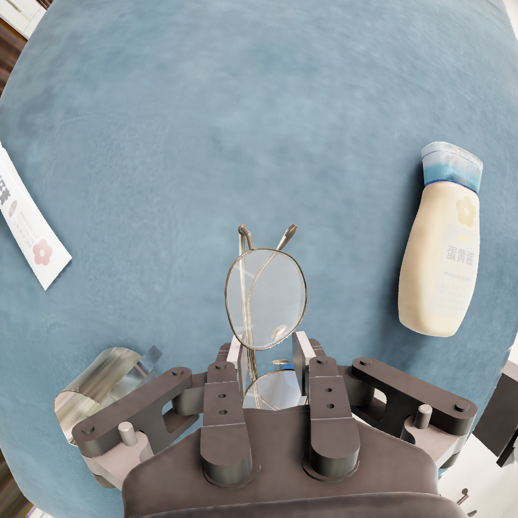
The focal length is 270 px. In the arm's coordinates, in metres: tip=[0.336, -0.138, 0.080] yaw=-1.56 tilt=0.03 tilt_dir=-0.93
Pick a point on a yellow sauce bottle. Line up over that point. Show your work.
Yellow sauce bottle: pixel (434, 287)
Going straight down, the gripper lands at: (265, 320)
Gap right in the picture ≈ 0.123 m
Gap up in the picture ≈ 0.026 m
Picture right, in the arm's axes = (cos(yaw), sin(yaw)) = (cos(-1.56), sin(-1.56)) = (0.011, -1.000)
Picture up, in the arm's axes = (-sin(yaw), cos(yaw)) = (1.000, 0.011)
Move = gap right × picture right + gap up × picture up = 0.123 × (0.011, -1.000) + 0.026 × (1.000, 0.011) = (0.027, -0.123) m
New position = tip + move = (0.336, -0.138) + (0.027, -0.123) = (0.363, -0.261) m
Length of the move = √(0.027² + (-0.123)²) = 0.126 m
Lined up already (within 0.02 m)? 0.126 ≥ 0.02, so no
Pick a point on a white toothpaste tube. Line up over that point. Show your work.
White toothpaste tube: pixel (33, 243)
Going straight down, the gripper lands at: (265, 320)
Gap right in the picture ≈ -0.214 m
Gap up in the picture ≈ 0.077 m
Picture right, in the arm's axes = (cos(yaw), sin(yaw)) = (cos(-1.56), sin(-1.56)) = (0.011, -1.000)
Picture up, in the arm's axes = (-sin(yaw), cos(yaw)) = (1.000, 0.011)
Move = gap right × picture right + gap up × picture up = -0.214 × (0.011, -1.000) + 0.077 × (1.000, 0.011) = (0.075, 0.215) m
New position = tip + move = (0.336, -0.138) + (0.075, 0.215) = (0.411, 0.077) m
Length of the move = √(0.075² + 0.215²) = 0.228 m
Lined up already (within 0.02 m)? 0.228 ≥ 0.02, so no
